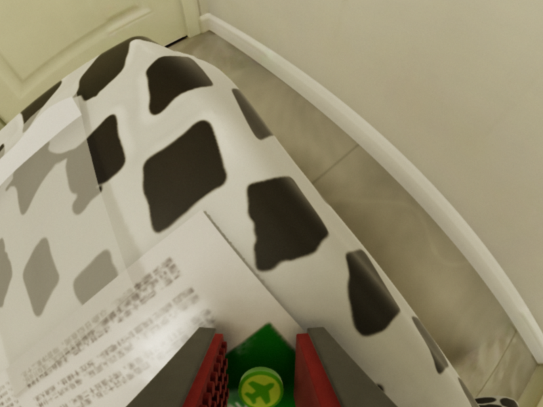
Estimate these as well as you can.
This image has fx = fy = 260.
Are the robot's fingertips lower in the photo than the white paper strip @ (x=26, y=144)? Yes.
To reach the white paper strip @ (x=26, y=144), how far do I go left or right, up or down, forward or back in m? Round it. Left: 0.11 m; up: 0.07 m; forward: 0.02 m.
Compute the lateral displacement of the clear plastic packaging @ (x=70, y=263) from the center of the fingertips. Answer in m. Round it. Left: 0.07 m.
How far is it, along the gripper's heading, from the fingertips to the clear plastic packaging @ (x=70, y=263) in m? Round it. About 0.01 m.
